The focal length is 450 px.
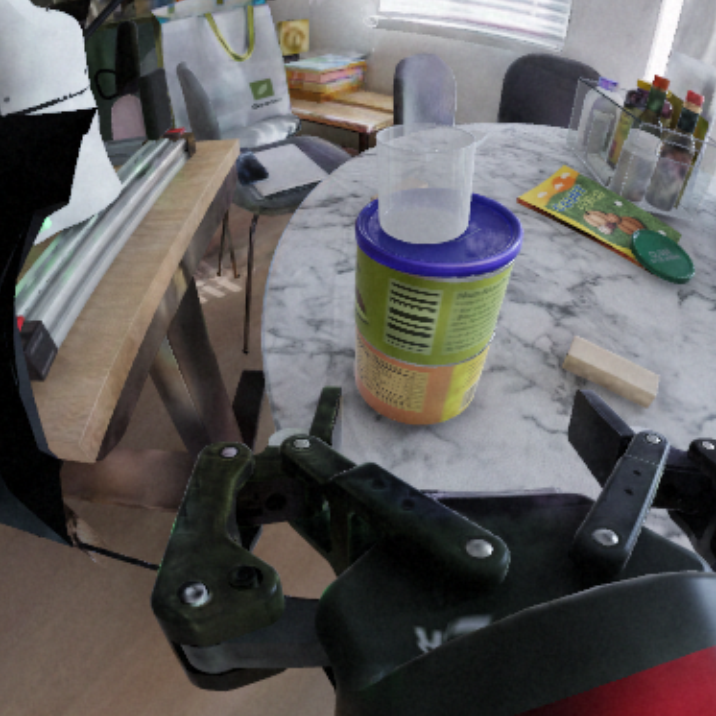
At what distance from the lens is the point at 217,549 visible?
0.256ft

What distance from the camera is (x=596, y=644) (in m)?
0.03

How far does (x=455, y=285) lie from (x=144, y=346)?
0.37 meters

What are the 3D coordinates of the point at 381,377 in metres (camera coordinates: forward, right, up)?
(0.261, 0.013, -0.011)

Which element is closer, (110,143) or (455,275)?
(455,275)

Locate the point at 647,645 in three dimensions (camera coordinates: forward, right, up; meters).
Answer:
(0.032, 0.028, -0.029)

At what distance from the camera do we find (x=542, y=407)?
0.29 meters

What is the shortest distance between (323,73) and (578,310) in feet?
5.88

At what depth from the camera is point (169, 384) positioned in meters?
0.62

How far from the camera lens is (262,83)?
139.5 centimetres

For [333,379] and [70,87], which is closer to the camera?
[333,379]

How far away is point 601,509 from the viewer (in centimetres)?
8.1

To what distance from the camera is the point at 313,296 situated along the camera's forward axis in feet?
1.21

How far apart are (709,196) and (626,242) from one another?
38.8cm

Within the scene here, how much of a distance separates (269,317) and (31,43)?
377mm

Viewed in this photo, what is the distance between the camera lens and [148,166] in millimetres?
557

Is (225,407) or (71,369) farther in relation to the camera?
(225,407)
